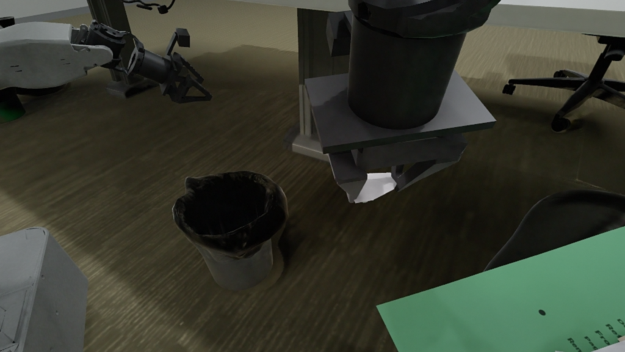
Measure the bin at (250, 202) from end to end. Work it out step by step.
True span ≈ 27.7 cm
Endpoints: (210, 272), (244, 170)
Span in pixels = √((244 − 210)² + (272 − 170)²) = 108 px
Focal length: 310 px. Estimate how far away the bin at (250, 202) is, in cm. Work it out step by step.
Distance = focal length × true span / span in pixels = 310 × 27.7 / 108 = 79.5 cm
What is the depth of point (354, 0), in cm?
13.9
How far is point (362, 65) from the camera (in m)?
0.158
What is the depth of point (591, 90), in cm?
146.5
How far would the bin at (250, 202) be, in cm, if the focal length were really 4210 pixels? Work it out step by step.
Distance = focal length × true span / span in pixels = 4210 × 27.7 / 108 = 1079.8 cm
